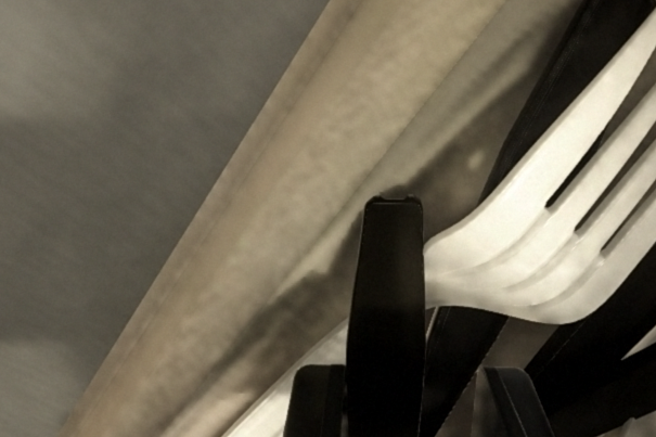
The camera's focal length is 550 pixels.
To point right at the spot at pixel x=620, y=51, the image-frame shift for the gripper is up.
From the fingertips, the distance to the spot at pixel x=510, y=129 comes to five centimetres.
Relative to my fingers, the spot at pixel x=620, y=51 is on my right.
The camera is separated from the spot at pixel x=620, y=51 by seven centimetres.
